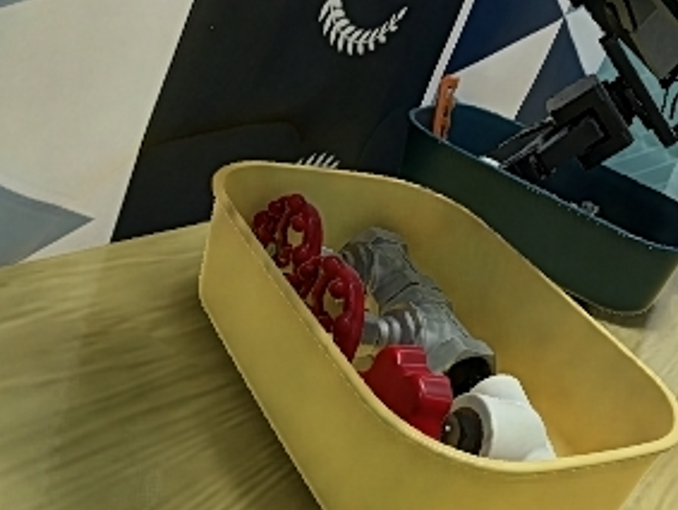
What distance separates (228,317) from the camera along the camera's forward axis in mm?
426

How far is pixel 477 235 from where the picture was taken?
1.673 feet

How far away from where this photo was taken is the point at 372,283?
0.479 meters

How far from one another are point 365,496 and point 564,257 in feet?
1.101

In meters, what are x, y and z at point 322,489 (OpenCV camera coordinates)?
(-0.005, 0.088, 0.353)

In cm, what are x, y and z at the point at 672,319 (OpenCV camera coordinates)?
(25.5, 5.2, 65.8)

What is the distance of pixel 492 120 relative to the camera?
77.9 centimetres

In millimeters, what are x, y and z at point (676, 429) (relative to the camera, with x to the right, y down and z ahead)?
(141, 74, 364)

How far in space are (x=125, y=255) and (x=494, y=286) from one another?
0.647 feet

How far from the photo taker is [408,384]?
349 mm

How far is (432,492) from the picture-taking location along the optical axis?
1.035ft

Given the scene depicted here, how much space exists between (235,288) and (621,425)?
0.190 metres

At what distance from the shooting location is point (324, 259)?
0.411 meters

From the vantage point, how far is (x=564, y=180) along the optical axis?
0.760 metres

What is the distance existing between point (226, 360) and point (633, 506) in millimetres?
207

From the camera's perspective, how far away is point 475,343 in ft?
1.435

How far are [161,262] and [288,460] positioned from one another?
15.7cm
